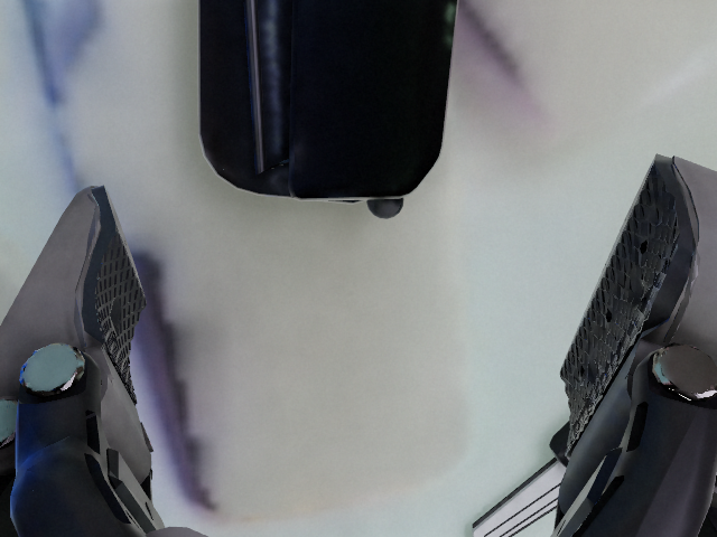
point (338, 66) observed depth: 15.6 cm
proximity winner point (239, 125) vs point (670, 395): Point (670, 395)
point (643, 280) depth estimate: 10.0 cm
